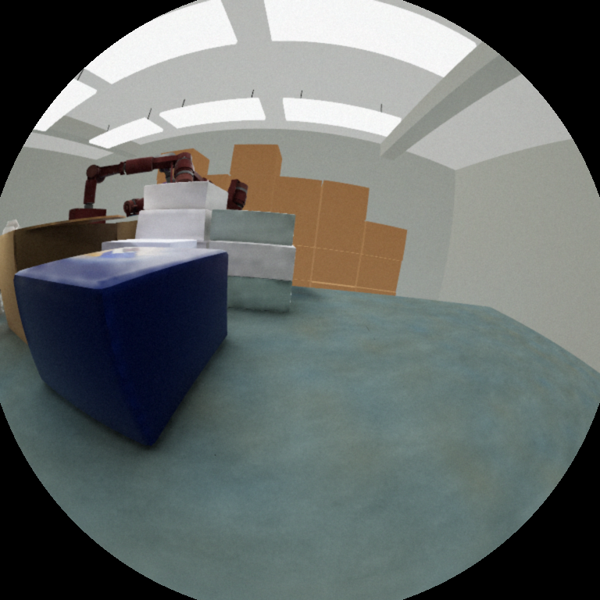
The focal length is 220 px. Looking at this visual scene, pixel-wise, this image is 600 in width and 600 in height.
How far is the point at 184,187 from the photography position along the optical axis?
42.5cm

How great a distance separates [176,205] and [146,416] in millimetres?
468

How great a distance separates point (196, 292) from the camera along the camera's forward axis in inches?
8.20

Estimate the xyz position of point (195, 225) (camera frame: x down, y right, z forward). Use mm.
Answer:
(-167, -234, 432)

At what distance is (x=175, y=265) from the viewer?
0.538 feet

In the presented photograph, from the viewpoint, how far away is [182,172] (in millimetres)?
577

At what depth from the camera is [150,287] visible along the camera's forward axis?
12.9 cm

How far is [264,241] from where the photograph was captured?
469 millimetres

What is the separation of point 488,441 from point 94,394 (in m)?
0.389

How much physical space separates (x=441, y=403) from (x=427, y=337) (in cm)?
23.8

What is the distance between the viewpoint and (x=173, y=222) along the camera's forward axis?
420mm

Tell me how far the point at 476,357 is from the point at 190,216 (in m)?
0.690

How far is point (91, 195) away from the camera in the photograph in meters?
0.435

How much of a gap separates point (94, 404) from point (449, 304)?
1048mm

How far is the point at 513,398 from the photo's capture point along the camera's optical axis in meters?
0.202

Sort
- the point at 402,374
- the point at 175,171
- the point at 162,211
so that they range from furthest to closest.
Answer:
the point at 175,171 > the point at 162,211 > the point at 402,374

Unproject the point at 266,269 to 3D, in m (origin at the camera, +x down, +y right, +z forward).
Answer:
(-0.063, -0.070, 0.451)

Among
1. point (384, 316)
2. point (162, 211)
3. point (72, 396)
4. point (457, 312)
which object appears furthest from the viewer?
point (457, 312)

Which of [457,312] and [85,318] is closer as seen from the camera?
[85,318]

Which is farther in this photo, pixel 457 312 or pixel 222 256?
pixel 457 312

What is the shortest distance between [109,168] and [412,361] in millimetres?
1057

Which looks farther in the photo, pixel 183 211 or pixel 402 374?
pixel 183 211

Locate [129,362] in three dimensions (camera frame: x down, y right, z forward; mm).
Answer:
(41, -111, 107)
